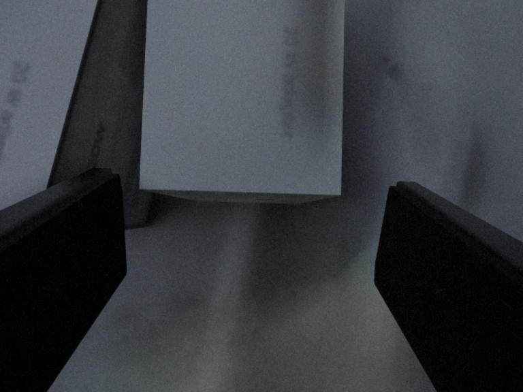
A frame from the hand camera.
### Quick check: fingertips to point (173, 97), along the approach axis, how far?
About 0.8 cm, forward only.

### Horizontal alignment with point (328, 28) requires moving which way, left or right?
Right, no doubt.

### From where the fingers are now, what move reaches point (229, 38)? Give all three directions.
0.5 cm left, 4.1 cm up and 1.2 cm forward in the gripper frame.

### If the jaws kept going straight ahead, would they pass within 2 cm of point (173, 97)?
No.

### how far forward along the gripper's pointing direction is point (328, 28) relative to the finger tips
About 1.4 cm, forward only.

